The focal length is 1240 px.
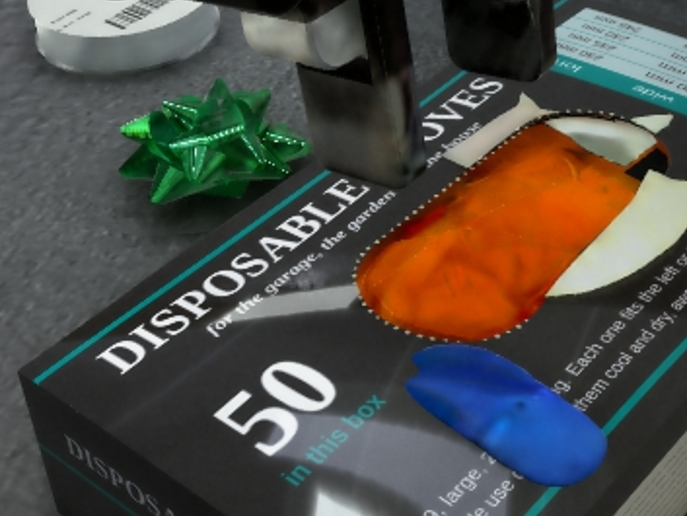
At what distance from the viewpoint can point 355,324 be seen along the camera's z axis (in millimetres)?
304

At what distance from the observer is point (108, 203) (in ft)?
1.46

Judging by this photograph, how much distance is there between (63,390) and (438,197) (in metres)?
0.12

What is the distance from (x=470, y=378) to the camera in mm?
286

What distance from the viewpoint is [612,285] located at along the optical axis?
0.31m

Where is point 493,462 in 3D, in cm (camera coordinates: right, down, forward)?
(3.2, 4.4, 27.0)

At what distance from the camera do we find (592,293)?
0.31 m

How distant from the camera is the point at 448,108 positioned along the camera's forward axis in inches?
15.01

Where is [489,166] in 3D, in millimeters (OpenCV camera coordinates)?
(42, -26, 362)

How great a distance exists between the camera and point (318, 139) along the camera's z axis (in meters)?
0.23

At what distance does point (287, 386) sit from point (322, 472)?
0.089ft

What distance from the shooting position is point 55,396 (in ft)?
0.96

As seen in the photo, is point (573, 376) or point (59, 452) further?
point (59, 452)

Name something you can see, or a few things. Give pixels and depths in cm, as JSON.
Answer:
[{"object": "dark box", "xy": [230, 511], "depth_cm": 26.2}, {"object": "green bow", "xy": [195, 139], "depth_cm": 43.2}]

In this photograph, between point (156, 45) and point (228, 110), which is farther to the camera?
point (156, 45)

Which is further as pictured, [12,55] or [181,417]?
[12,55]

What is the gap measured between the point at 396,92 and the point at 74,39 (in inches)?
12.73

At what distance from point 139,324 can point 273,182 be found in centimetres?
15.2
